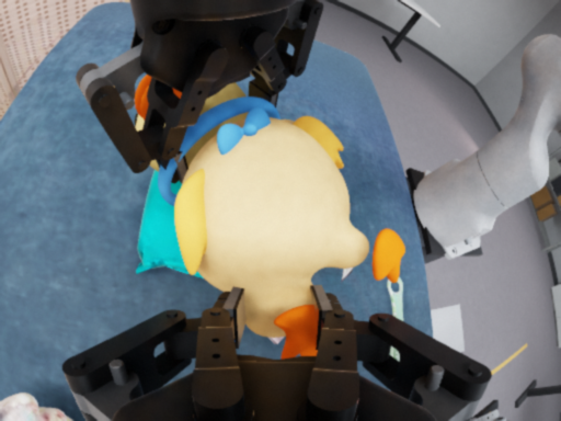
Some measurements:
Operator: Please report the left/right offset of the light green brush at [398, 315] from the gripper. Report lengths in inches. Count right as positive.
Robot: 6.4
Operator: Estimate the camera's range to the light green brush at [398, 315]. Report lengths in inches.
Robot: 12.6
